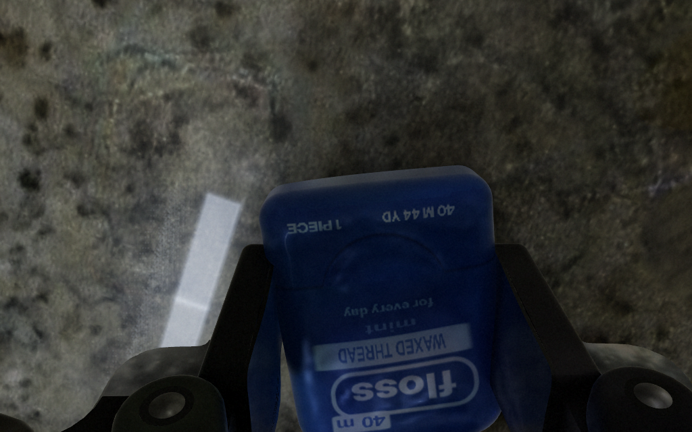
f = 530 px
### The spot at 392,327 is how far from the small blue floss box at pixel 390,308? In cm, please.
around 0.4 centimeters

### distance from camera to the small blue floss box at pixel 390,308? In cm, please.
around 9.0 centimeters

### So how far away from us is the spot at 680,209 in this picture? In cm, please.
around 13.6 centimeters

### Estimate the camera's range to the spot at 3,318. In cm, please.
around 14.4 centimeters

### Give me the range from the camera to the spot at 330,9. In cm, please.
around 12.4 centimeters

